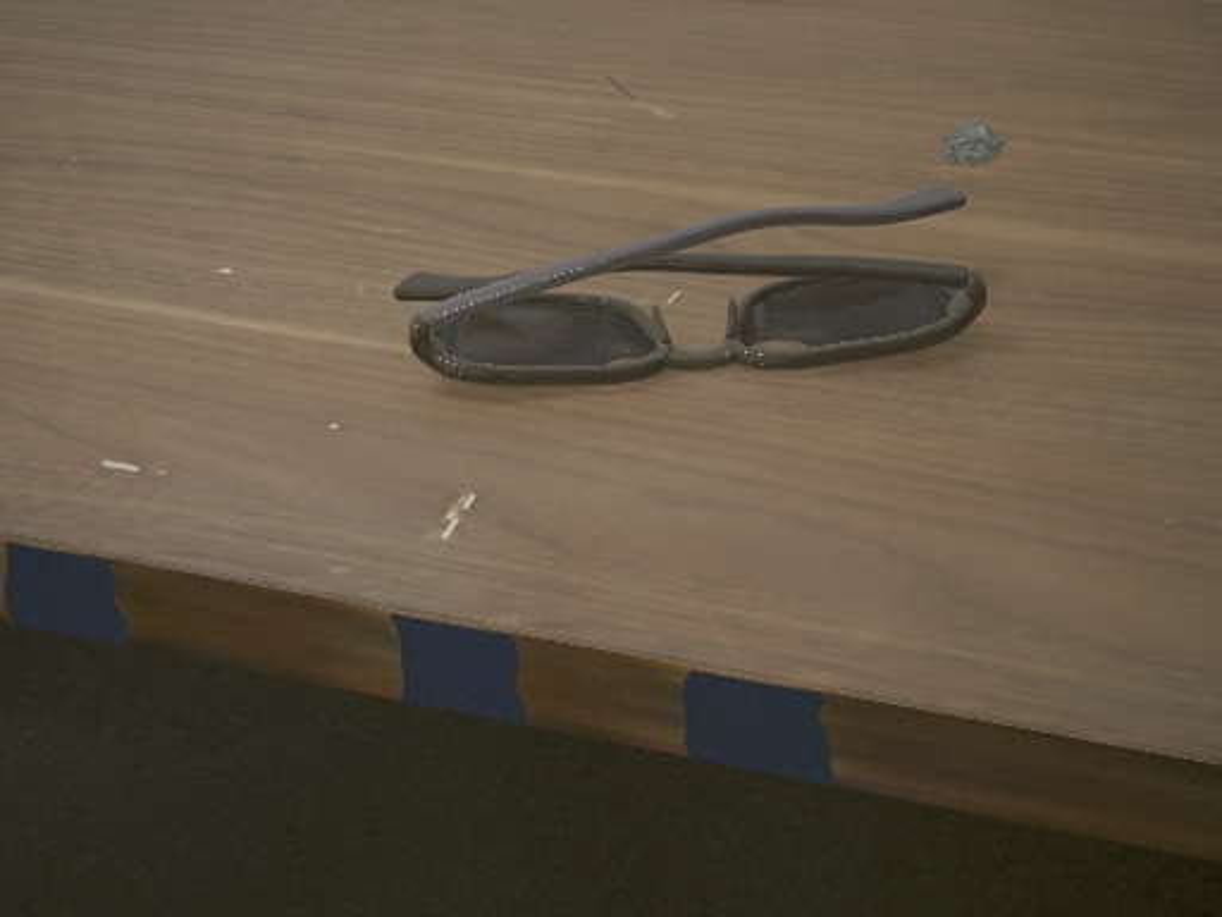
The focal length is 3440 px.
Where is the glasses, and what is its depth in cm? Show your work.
Location: (886, 323)
Opposite edges: (409, 343), (964, 265)
Span in pixels = √((964 - 409)² + (343 - 265)²) = 560 px
Physical span ≈ 13.4 cm
Distance = focal length · physical span / span in pixels = 3440 · 13.4 / 560 = 82.3 cm
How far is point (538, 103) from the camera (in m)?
0.979
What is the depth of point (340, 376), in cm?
83.4
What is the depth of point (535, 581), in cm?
74.2
